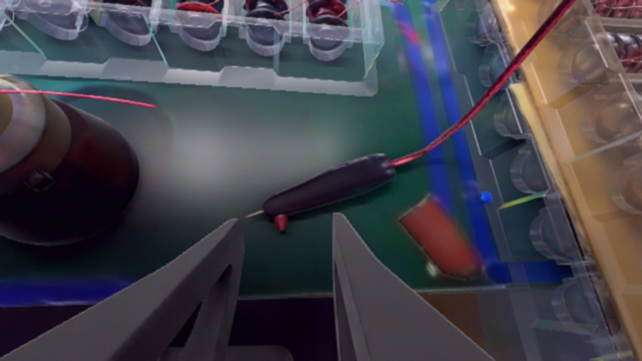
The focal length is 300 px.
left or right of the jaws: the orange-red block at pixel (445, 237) Right, I think.
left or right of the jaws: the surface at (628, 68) Right, I think.
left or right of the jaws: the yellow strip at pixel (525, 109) Right, I think.
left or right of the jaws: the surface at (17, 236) Left, I think.
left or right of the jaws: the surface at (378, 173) Right, I think.
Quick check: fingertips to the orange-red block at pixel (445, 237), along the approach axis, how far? 109 millimeters.
